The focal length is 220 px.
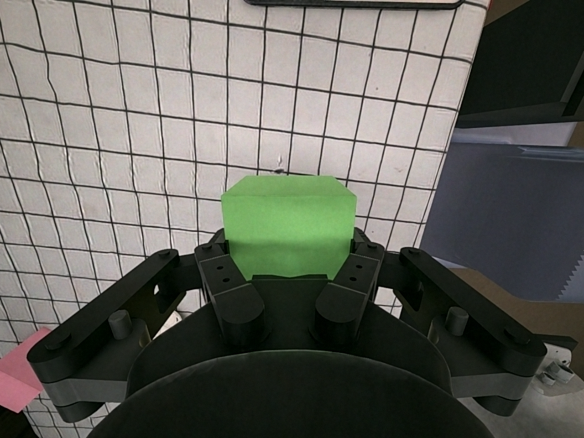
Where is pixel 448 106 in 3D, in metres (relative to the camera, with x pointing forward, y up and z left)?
(0.254, 0.130, -0.182)

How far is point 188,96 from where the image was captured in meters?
0.247

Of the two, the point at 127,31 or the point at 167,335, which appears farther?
the point at 127,31

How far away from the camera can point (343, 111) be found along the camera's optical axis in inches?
10.01

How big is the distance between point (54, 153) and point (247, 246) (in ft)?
1.034

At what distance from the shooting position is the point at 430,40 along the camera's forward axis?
0.232 metres

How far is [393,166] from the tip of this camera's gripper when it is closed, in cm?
19.3

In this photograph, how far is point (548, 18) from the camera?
277mm

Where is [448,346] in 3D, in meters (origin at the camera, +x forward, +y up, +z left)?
(0.066, -0.039, -0.047)

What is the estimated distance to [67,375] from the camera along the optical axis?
0.188 ft

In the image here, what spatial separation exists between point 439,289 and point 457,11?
29.9cm

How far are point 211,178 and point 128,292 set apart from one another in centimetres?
21.7

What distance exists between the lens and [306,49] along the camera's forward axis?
23.2 cm

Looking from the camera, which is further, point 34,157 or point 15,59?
point 34,157

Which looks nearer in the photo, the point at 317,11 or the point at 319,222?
the point at 319,222

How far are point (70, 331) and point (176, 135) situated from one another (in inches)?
9.80

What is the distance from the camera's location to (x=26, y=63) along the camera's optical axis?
0.771ft

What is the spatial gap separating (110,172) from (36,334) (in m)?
0.306

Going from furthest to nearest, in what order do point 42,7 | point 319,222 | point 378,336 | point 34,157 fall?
point 34,157 > point 42,7 > point 319,222 > point 378,336

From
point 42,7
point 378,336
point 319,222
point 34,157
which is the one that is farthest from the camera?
point 34,157

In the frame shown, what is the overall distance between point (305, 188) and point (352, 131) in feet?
0.555

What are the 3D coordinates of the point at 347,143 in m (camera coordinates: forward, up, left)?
(0.266, 0.092, -0.068)

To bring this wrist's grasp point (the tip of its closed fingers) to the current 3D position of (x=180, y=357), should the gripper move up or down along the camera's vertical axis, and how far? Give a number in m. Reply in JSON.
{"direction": "down", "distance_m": 0.025}

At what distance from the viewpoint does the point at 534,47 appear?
290 mm

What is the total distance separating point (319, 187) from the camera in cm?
13.4

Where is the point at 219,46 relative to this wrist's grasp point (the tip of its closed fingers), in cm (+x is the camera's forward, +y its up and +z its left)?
(7.5, 19.2, 7.5)

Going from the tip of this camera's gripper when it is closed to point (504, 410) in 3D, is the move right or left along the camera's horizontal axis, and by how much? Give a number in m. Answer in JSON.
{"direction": "right", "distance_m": 0.062}
